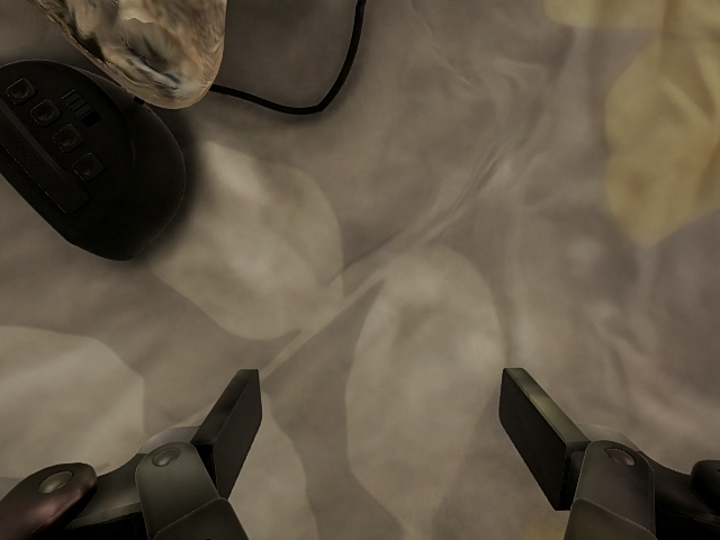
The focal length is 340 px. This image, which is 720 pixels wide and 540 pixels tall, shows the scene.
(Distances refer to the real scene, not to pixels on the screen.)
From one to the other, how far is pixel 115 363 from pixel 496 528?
21.9 centimetres

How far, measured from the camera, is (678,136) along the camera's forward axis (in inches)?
6.56

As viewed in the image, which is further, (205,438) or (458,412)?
(458,412)

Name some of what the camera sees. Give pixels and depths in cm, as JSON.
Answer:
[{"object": "black electronic gadget", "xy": [115, 173], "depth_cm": 15.5}]

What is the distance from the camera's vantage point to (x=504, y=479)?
0.595ft

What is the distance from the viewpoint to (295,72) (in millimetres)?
189

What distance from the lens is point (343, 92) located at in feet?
0.606

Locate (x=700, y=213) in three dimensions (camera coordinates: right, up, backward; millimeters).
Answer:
(177, 30, -175)

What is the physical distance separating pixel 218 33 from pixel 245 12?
0.318 ft

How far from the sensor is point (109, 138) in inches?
6.11

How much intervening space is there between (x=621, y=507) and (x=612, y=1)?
224 mm

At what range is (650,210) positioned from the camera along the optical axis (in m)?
0.174

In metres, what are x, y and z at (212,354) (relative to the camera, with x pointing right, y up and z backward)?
(-0.077, -0.044, -0.176)

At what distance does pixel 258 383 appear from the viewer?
117 mm

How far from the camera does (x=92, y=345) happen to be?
19.1 centimetres

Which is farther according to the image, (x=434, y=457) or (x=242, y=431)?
(x=434, y=457)

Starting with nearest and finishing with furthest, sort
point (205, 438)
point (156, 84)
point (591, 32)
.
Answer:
point (205, 438)
point (156, 84)
point (591, 32)

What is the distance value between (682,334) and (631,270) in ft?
0.155
